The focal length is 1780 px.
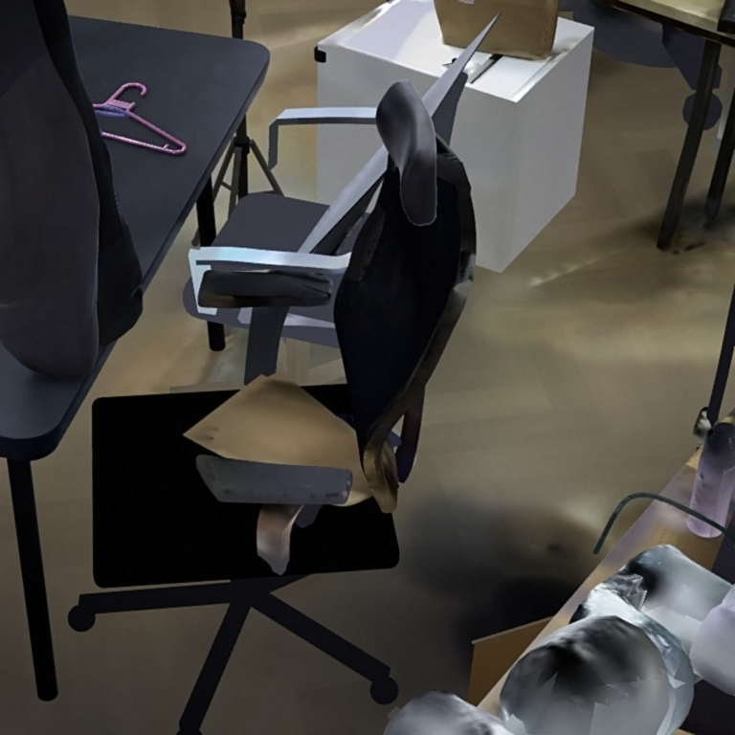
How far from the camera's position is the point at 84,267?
2.730 meters

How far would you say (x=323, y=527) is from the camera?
3.087 meters

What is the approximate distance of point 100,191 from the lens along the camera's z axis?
2.756m

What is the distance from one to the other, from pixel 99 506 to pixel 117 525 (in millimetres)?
62

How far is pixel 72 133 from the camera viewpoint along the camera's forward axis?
8.660 feet

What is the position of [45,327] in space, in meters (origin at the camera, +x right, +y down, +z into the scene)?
(-0.499, -0.062, 2.756)

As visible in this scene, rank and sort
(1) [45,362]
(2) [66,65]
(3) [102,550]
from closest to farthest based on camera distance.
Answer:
(2) [66,65], (1) [45,362], (3) [102,550]

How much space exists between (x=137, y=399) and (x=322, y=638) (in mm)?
569

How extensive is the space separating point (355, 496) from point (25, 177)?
33.36 inches

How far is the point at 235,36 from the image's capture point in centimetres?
389.9

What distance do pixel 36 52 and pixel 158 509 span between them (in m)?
0.903

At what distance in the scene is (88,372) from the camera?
2870 mm

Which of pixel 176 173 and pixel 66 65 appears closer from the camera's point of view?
pixel 66 65

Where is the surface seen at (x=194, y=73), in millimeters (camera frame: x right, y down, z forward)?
(-354, -604, 3647)

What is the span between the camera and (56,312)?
2.736 meters

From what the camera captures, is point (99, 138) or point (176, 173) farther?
point (176, 173)

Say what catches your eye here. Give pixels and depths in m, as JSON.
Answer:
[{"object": "black flat panel", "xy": [177, 481], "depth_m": 3.170}, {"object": "pink hanger", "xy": [113, 103], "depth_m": 3.533}, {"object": "office chair", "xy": [355, 185], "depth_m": 3.516}]

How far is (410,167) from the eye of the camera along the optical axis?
270.8 centimetres
